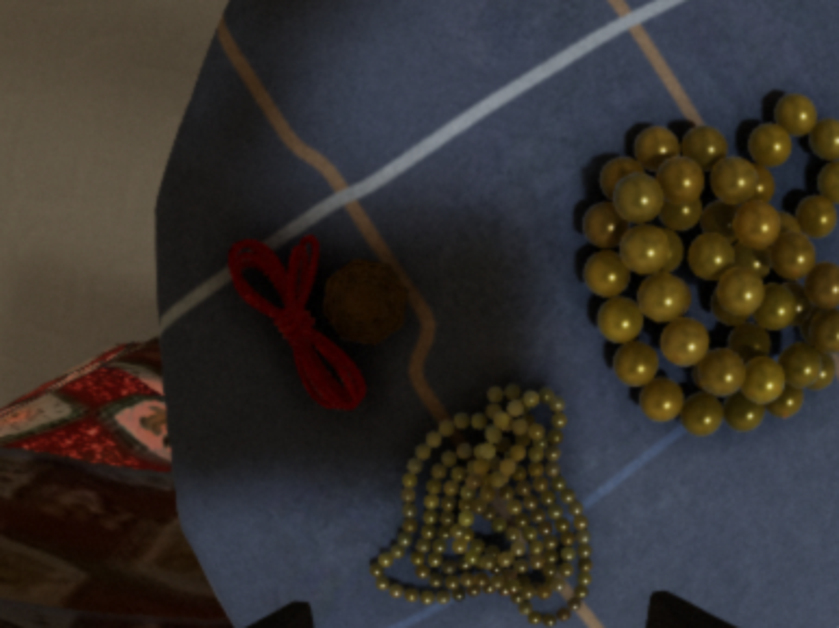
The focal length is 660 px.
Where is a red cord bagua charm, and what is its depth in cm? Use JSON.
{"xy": [301, 324], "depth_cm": 15.6}
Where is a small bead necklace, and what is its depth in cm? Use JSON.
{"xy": [555, 511], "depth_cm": 16.3}
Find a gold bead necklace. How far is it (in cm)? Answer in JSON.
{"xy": [722, 366], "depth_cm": 14.0}
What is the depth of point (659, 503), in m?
0.17
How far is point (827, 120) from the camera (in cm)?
14.7
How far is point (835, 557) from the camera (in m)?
0.17
